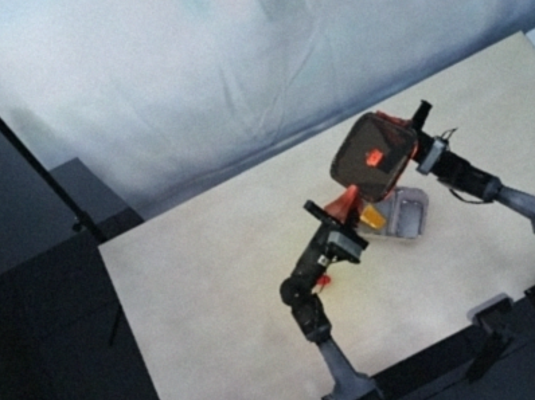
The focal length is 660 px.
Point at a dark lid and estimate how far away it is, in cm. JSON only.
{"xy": [387, 155], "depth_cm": 122.8}
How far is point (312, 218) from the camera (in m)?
1.872
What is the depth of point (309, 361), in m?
1.745
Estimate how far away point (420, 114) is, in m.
1.341
